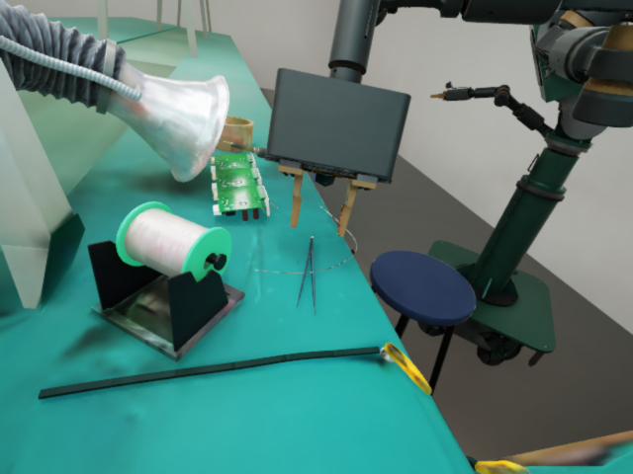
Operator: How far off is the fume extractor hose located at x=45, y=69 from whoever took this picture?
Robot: 33.1 cm
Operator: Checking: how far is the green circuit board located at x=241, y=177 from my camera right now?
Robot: 50.1 cm
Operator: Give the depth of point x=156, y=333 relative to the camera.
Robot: 26.2 cm
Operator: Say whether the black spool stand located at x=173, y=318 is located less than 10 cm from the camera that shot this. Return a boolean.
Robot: false
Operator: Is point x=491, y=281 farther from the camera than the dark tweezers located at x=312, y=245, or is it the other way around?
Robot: point x=491, y=281
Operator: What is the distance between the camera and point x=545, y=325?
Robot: 115.2 cm
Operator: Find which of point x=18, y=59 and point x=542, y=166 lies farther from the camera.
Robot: point x=542, y=166
